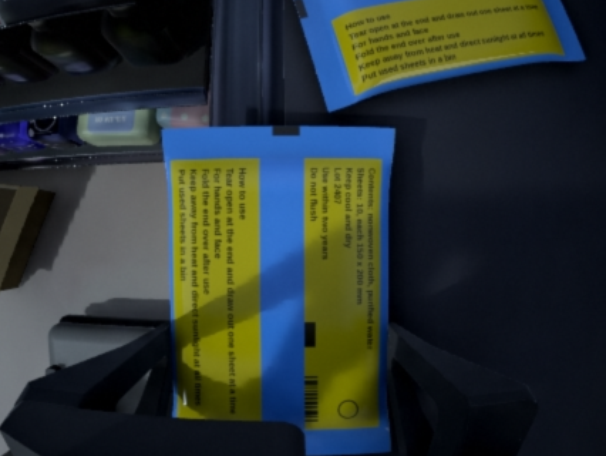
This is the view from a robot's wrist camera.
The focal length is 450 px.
How far is the spot at pixel (430, 292) from where the picture was taken?
A: 18.0 cm
B: 3.8 cm
C: 1.8 cm
D: 8.3 cm
A: 18.0 cm
So how much further back is the spot at pixel (40, 227) than the spot at pixel (588, 43), then?
A: 726.2 cm
B: 97.2 cm
C: 371.5 cm
D: 190.1 cm
B: 97.2 cm
Based on this photo, what's the distance between the spot at pixel (482, 178) and the wipes packet at pixel (249, 210)?
A: 23.7 cm
B: 9.9 cm
C: 15.3 cm
B: 9.9 cm
